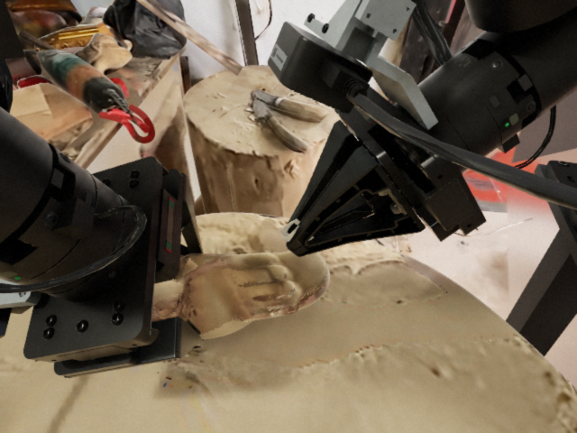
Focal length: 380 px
Tell which is farther away: the spot at (386, 208) or the pliers seen at (314, 111).
A) the spot at (386, 208) B) the pliers seen at (314, 111)
B)
Estimate how far from the lens the wooden stick seen at (157, 7) is.
A) 35.3 cm B) 70.7 cm C) 8.8 cm D) 17.7 cm
B)
Give the depth of the long dark brown bar seen at (246, 30) relative to the camera.
A) 146.1 cm B) 86.5 cm C) 30.4 cm D) 51.3 cm
B)
Has the spot at (353, 93) got more than 21 cm of space between it and the camera?
A) Yes B) No
B)
Give an estimate of the distance between the wooden stick seen at (157, 7) and the long dark brown bar seen at (246, 30).
A) 14.2 cm B) 22.0 cm C) 9.2 cm
B)
What's the depth to the spot at (572, 251)?
A) 19.9 cm B) 35.8 cm
B)
is the spot at (467, 62) nearer to camera compared to the spot at (218, 82)
A) No B) Yes
B)
Estimate the real-world distance between the pliers seen at (314, 111) and the spot at (218, 82).
A) 10.3 cm B) 22.5 cm C) 4.7 cm
B)
